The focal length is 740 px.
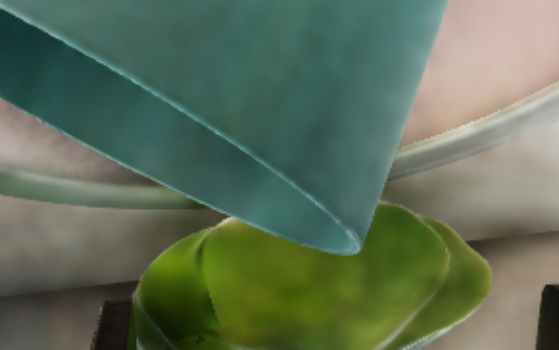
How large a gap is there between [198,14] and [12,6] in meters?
0.014

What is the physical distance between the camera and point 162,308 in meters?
0.149

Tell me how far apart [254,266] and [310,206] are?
3.8 cm

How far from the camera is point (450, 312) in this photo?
0.153m

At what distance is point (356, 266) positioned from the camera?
0.475 ft

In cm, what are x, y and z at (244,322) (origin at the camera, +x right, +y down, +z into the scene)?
(-0.7, 2.8, 14.1)

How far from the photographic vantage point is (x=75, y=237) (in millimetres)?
168

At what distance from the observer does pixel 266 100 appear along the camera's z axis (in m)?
0.060

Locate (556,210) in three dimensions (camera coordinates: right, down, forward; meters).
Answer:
(0.066, 0.008, 0.187)

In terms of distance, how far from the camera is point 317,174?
2.58 inches

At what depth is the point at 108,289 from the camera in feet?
0.648

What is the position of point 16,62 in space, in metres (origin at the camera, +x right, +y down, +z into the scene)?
(-0.045, -0.019, 0.121)

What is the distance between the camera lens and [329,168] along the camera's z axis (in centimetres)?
6.7

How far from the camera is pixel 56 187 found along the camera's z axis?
141 millimetres
